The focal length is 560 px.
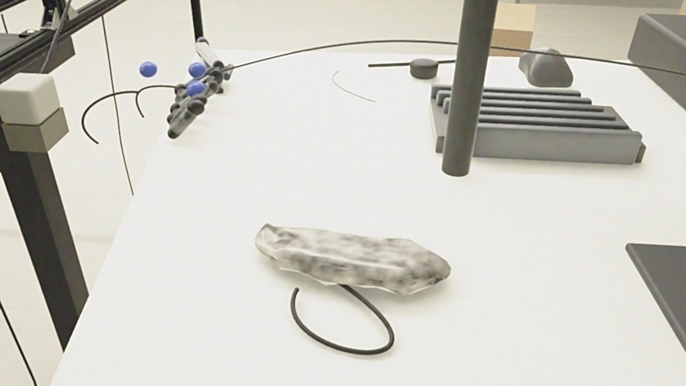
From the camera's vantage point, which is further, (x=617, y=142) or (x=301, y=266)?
(x=617, y=142)

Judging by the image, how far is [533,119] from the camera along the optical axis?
0.57 m

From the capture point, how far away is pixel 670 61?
28.27 inches

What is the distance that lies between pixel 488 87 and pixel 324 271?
35.3 cm

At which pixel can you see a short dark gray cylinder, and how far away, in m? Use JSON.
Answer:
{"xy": [421, 63], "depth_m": 0.745}

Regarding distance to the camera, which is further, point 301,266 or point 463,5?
point 463,5

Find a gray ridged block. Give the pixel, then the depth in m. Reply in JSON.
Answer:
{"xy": [515, 121], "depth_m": 0.570}

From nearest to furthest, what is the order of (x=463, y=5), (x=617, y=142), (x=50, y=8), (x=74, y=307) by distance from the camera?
1. (x=463, y=5)
2. (x=617, y=142)
3. (x=50, y=8)
4. (x=74, y=307)

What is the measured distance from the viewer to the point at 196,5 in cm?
138.6

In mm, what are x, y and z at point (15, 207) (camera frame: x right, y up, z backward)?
(-495, -22, -849)

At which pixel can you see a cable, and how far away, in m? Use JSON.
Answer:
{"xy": [325, 343], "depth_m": 0.355}

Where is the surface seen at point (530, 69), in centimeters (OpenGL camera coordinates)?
(24.7, 16.3, -74.1)

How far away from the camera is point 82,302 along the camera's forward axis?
0.98 metres

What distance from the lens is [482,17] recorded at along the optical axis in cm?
45.9

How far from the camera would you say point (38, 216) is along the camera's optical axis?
0.85 meters

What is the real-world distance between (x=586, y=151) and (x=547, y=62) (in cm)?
21.9

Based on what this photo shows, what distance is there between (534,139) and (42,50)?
633mm

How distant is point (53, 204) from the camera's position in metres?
0.87

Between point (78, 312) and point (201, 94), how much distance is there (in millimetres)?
577

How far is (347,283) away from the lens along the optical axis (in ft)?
1.29
